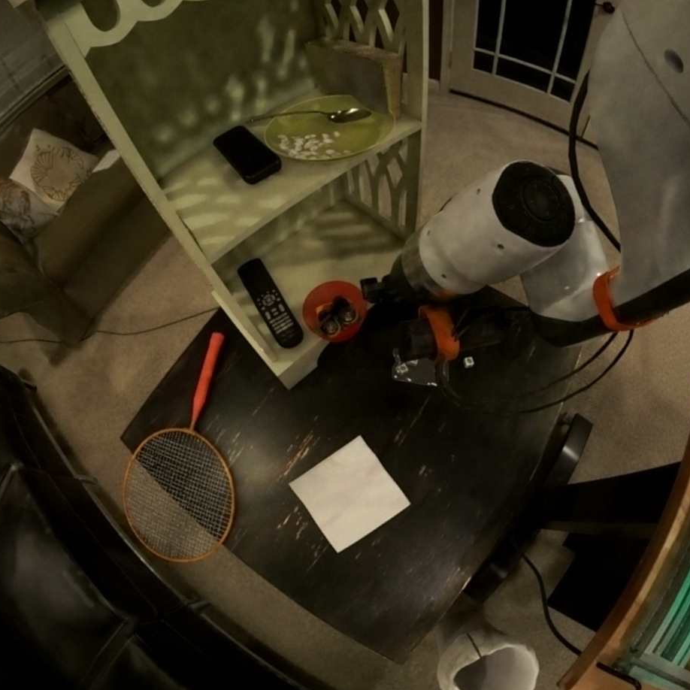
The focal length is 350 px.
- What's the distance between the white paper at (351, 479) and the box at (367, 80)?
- 672 mm
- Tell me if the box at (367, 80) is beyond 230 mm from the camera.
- Yes
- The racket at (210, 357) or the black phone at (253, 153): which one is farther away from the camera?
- The racket
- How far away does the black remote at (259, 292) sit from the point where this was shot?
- 694 mm
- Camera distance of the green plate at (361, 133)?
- 442 mm
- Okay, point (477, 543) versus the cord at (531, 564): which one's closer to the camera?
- The cord at (531, 564)
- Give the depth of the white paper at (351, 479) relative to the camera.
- 639 mm
